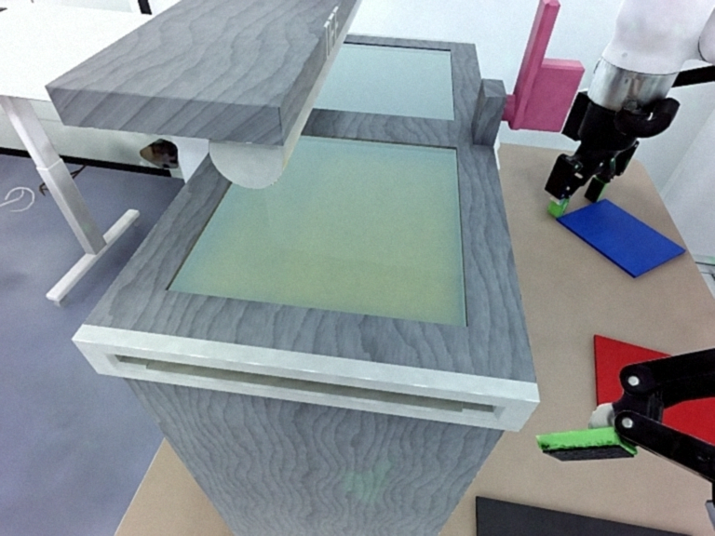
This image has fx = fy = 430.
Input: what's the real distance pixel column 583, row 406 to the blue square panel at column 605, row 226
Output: 31.9 cm.
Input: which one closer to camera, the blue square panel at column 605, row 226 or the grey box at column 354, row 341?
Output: The grey box.
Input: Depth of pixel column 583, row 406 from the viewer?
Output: 43.7 cm.
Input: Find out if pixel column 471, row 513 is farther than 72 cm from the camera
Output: No.
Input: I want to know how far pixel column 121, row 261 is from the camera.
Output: 181.9 cm.
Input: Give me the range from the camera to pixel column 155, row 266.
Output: 14.3 cm.
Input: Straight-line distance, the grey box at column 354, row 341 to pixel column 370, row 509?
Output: 13.9 cm.
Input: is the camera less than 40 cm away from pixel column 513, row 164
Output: No.
